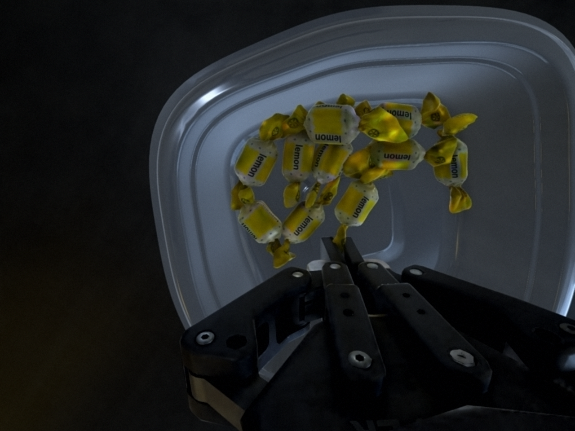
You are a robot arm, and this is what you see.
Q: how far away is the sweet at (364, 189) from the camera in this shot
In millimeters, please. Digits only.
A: 147
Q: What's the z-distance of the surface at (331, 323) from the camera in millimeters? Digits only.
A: 84
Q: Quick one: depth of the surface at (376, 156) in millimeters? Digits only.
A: 141
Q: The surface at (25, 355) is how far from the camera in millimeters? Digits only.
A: 194
